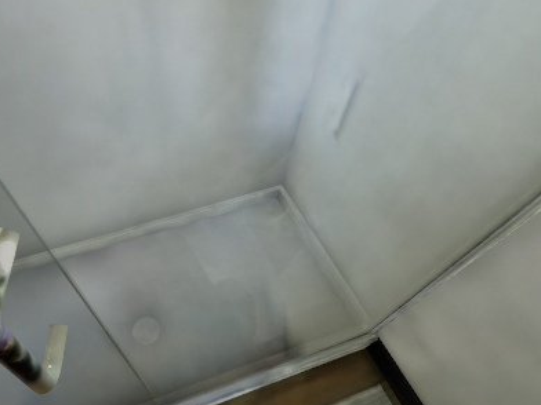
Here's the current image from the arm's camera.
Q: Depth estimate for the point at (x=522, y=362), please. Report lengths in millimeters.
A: 878 mm.
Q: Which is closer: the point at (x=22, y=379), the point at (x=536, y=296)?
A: The point at (x=22, y=379).
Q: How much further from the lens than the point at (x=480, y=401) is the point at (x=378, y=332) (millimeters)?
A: 308 mm.
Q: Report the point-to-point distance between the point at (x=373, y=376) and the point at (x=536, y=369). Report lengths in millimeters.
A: 579 mm.
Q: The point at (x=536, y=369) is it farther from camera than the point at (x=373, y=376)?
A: No.
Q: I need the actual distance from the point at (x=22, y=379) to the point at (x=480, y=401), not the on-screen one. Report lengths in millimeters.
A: 1095 mm.
